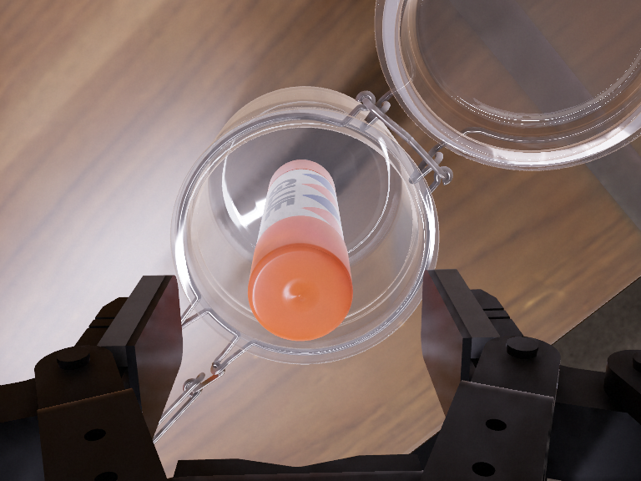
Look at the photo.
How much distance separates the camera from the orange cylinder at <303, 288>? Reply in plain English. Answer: Somewhere near 6.6 inches.
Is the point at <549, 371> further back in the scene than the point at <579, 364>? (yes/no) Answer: no
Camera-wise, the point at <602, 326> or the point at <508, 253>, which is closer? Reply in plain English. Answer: Should be the point at <508, 253>.
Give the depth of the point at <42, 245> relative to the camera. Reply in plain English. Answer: Maybe 10.9 inches.
